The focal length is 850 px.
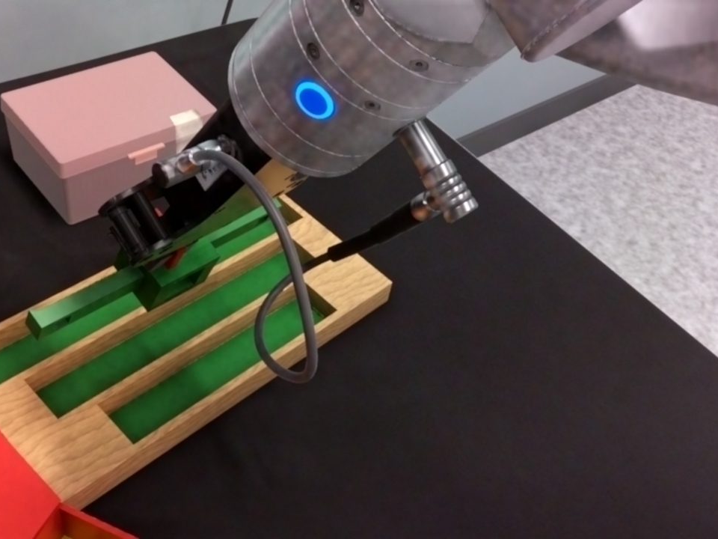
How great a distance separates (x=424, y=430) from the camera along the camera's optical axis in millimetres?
496

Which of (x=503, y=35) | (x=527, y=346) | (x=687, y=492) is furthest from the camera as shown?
(x=527, y=346)

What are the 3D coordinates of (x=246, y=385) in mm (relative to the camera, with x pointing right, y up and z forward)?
(-64, -65, 484)

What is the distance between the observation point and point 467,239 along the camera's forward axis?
61.6 cm

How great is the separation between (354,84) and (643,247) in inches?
65.88

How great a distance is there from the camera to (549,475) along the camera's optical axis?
0.49m

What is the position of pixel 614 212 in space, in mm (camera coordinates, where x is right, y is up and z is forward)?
(560, 124, 1857)

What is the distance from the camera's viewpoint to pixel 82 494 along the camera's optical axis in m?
0.42

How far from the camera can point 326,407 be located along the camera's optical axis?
0.50 meters

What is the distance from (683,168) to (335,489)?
1780 millimetres

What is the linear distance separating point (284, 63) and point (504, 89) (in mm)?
1645

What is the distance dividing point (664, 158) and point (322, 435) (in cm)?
176.1

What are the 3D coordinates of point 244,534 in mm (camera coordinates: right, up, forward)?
(-58, -135, 436)

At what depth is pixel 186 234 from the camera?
1.069ft

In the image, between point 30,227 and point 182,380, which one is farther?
point 30,227

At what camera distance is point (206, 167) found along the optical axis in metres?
0.28

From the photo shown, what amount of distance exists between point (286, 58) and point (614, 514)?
13.69 inches

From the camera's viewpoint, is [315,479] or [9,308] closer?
[315,479]

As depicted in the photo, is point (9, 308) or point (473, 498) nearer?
point (473, 498)

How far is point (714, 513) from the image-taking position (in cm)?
48.6

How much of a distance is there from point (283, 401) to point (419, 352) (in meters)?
0.09

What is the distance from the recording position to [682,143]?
2090mm

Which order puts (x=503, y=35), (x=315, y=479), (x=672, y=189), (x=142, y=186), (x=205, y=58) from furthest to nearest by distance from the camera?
1. (x=672, y=189)
2. (x=205, y=58)
3. (x=315, y=479)
4. (x=142, y=186)
5. (x=503, y=35)
